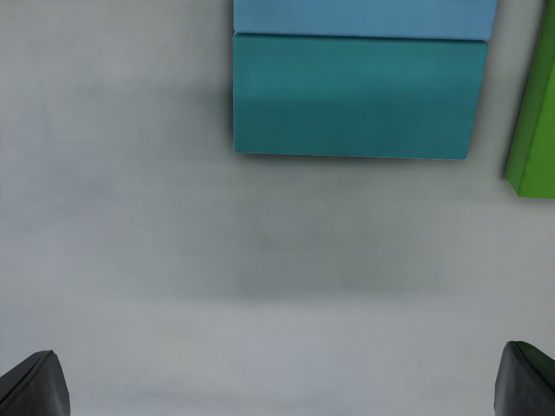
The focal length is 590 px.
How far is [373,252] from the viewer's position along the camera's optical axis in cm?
18.8

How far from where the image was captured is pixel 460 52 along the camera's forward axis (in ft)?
0.477

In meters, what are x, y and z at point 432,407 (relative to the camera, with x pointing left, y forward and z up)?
(-0.058, 0.220, -0.074)

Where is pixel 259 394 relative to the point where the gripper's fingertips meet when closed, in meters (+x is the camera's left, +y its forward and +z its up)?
(0.006, 0.120, -0.040)

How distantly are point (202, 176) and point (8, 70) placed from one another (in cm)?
6.0

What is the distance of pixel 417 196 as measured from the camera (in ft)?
0.586

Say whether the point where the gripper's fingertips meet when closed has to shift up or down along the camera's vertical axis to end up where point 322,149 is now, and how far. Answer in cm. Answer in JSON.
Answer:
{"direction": "up", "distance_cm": 4.4}

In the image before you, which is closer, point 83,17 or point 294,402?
point 83,17

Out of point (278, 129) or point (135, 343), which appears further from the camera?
point (135, 343)

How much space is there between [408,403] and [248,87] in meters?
0.136

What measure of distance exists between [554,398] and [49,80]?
0.472ft

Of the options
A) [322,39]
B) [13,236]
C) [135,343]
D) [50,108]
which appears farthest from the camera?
[135,343]

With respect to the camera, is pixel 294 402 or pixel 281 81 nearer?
pixel 281 81

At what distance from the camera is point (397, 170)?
6.88 inches

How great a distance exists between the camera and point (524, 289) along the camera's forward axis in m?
0.194

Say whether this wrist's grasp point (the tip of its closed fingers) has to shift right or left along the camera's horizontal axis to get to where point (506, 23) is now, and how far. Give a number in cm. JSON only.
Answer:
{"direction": "right", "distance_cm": 6.0}

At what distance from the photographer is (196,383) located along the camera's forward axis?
0.711ft

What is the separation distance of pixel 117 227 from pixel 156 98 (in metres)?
0.045

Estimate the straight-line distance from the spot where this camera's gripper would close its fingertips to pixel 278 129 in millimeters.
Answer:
75

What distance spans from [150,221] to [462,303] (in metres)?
0.105

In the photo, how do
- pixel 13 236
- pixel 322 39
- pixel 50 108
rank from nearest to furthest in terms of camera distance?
pixel 322 39
pixel 50 108
pixel 13 236

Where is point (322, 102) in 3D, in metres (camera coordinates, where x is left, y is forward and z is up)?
(-0.012, 0.152, 0.027)

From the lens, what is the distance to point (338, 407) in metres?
0.221

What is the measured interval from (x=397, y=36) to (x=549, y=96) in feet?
0.139

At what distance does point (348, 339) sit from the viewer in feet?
0.674

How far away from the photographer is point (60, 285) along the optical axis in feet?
0.645

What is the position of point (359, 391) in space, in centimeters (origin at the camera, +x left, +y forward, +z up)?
(-3.0, 21.7, -6.7)
